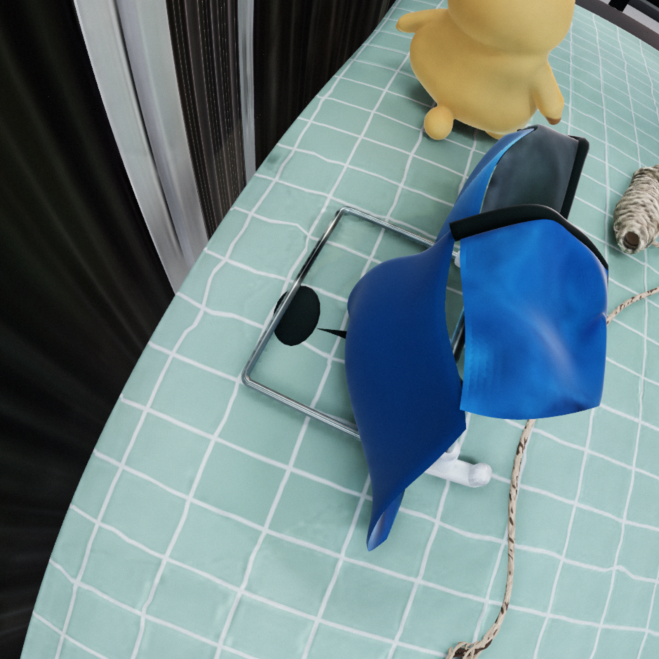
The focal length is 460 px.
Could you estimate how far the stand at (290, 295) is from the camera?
11.4 inches
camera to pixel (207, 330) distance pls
11.2 inches
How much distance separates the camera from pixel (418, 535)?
9.6 inches
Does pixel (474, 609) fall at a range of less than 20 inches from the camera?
yes
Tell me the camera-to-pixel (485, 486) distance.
10.2 inches
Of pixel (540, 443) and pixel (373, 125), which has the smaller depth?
pixel (540, 443)
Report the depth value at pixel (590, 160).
15.5 inches
